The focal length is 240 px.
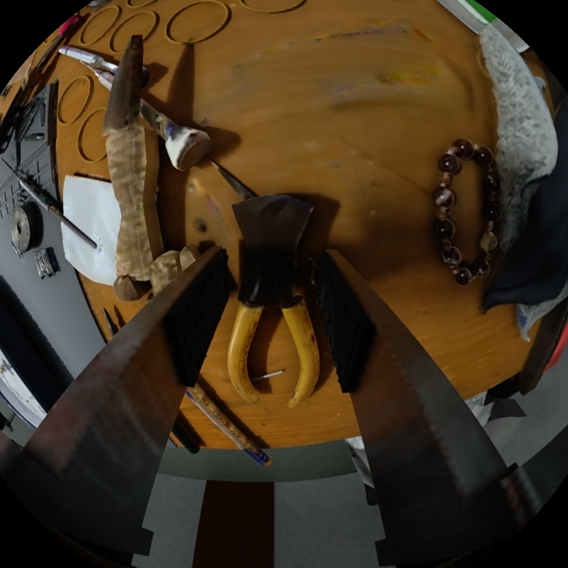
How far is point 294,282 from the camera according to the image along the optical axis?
0.092m

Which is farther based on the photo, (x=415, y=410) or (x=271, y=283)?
(x=271, y=283)

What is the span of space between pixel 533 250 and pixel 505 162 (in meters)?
0.051

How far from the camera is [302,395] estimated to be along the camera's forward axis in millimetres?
122

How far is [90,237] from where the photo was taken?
0.306ft

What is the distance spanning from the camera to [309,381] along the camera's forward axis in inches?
4.54

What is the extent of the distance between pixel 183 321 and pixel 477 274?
0.143 meters

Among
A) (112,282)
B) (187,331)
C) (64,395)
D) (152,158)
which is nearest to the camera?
(64,395)

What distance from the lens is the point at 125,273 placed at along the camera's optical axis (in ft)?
0.279

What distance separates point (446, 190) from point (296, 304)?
0.086 m

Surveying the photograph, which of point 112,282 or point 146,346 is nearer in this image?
point 146,346

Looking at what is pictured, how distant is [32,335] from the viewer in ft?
0.410

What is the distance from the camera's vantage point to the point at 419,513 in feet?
0.053

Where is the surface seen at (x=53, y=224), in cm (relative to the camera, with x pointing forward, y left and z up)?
(9.0, 13.9, 3.6)

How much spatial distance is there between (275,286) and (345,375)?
0.049 metres

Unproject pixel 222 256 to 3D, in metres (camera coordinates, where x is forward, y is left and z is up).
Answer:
(0.084, 0.023, 0.010)

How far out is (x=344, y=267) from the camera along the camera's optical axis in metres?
0.072
